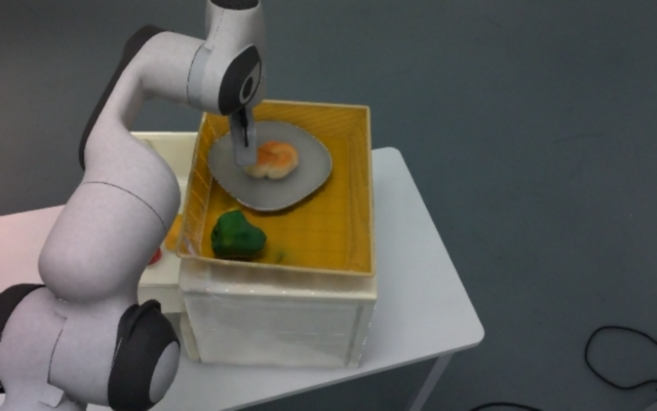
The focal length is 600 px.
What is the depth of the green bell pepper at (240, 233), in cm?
105.3
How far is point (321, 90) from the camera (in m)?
2.896
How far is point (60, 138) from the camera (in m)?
2.609
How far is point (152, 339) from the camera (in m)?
0.623
